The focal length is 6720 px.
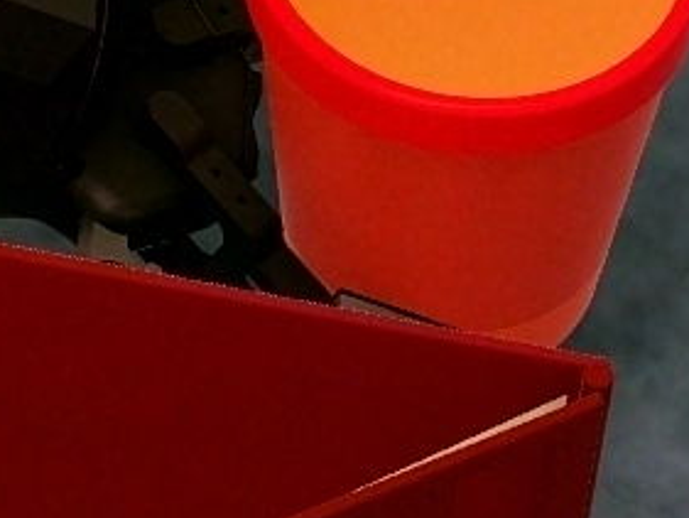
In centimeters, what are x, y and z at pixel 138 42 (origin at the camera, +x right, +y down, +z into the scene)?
(-5.0, -5.3, 163.9)

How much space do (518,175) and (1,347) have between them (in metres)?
0.182

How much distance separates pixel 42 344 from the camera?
4.750 feet

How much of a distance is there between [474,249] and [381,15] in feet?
0.228

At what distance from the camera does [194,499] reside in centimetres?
148.6

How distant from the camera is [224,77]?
64.90 inches

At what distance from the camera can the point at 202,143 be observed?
5.328ft

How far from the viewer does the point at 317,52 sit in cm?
156.8

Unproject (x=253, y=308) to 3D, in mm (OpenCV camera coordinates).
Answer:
(-19, 10, 1422)

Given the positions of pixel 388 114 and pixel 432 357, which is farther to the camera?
pixel 388 114

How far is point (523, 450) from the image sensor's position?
141.1 centimetres

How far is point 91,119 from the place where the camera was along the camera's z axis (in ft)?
5.316

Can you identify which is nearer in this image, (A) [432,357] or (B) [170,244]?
(A) [432,357]

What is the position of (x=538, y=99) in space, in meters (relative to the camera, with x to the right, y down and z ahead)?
(0.045, -0.037, 1.562)

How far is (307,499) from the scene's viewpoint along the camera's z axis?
1.478m

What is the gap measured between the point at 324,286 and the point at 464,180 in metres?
0.079

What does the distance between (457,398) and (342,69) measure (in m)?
0.151

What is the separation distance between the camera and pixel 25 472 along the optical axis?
1490 mm

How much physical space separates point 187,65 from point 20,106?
0.210 ft

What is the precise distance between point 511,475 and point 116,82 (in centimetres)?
21.7
